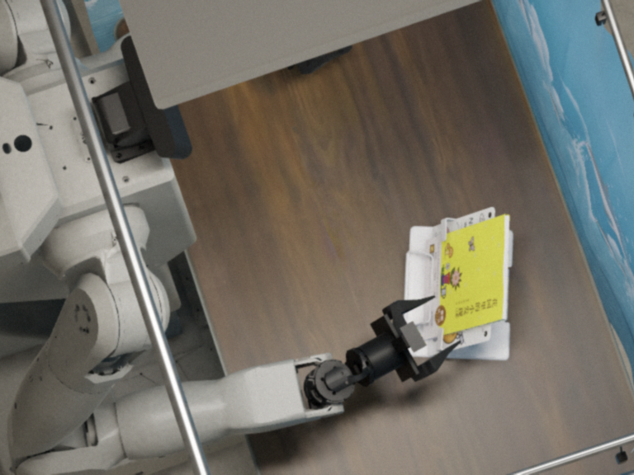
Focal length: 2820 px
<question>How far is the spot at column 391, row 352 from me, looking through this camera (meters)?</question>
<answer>4.25</answer>
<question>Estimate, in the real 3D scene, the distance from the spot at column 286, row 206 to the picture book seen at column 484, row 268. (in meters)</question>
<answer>0.38</answer>
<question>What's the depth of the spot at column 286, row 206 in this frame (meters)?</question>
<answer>4.53</answer>
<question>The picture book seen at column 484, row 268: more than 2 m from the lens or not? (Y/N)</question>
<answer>Y</answer>
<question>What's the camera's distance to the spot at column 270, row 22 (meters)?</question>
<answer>2.57</answer>
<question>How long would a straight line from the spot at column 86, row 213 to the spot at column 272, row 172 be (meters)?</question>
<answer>0.75</answer>
